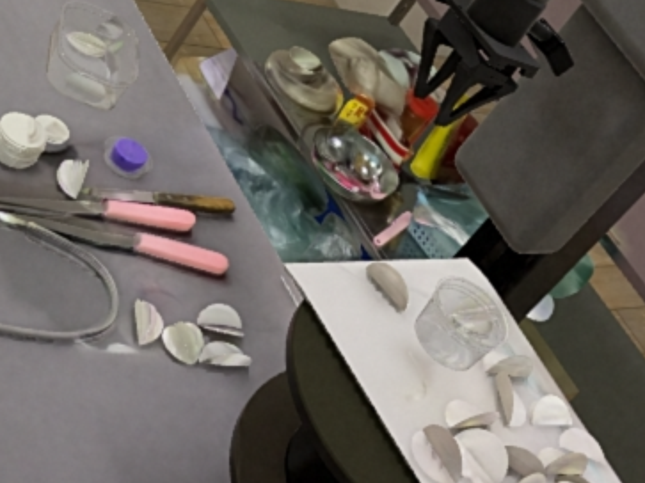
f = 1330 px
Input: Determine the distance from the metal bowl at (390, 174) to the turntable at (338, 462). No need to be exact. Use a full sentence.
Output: The estimated distance from the turntable at (338, 462) to the metal bowl at (390, 174) is 1.6 m.
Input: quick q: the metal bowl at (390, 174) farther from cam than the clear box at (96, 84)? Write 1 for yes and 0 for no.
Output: 1
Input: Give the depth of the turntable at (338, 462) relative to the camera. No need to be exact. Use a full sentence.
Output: Seen from the camera, the turntable at (338, 462) lies at a depth of 1.0 m.
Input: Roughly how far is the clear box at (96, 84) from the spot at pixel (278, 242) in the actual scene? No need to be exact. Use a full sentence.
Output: The 3D distance between the clear box at (96, 84) and the spot at pixel (278, 242) comes to 1.1 m.
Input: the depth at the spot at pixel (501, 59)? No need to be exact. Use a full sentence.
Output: From where the picture was taken, the spot at pixel (501, 59) is about 1.1 m away.
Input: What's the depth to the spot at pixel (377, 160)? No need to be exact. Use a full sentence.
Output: In camera coordinates, the spot at pixel (377, 160) has a depth of 2.6 m.
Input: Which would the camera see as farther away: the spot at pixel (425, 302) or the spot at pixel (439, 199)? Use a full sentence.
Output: Looking at the spot at pixel (425, 302) and the spot at pixel (439, 199), the one further back is the spot at pixel (439, 199).
